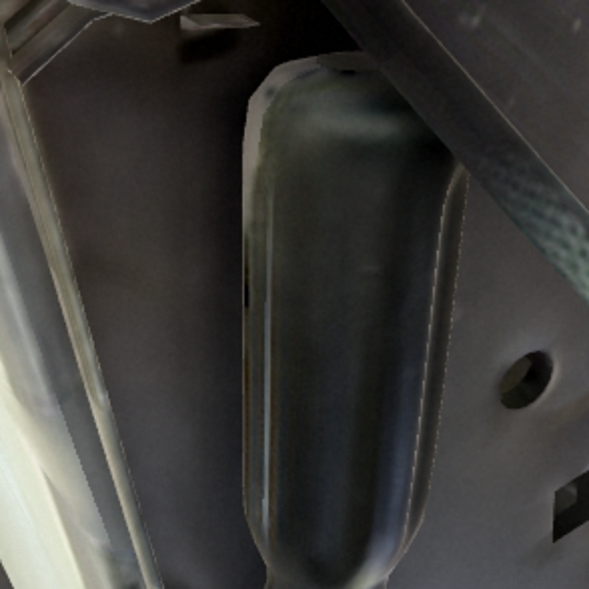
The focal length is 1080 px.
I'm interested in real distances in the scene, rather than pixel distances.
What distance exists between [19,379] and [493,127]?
7.2 cm

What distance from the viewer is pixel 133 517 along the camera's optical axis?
0.150 meters

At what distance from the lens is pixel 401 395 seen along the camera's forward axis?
13.0 cm

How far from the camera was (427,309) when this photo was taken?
4.99 inches

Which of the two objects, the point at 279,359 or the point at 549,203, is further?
the point at 279,359

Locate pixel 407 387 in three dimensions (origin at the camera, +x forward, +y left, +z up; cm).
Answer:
(13.0, -1.4, -1.1)

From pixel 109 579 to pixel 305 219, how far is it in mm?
73

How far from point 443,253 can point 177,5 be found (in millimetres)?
41

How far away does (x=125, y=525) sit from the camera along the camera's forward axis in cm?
15.6

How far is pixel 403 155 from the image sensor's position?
0.115 metres

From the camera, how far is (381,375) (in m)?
0.128

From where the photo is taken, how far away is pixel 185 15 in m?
0.121

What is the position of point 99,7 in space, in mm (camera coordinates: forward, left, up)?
(109, 19, 28)

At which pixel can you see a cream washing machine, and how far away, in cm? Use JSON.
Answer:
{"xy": [5, 345], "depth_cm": 13.9}

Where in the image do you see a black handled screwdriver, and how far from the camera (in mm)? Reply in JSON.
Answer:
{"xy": [353, 371], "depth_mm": 128}

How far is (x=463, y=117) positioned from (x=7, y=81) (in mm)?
47

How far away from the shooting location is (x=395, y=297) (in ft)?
0.404

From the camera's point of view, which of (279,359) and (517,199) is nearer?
(517,199)
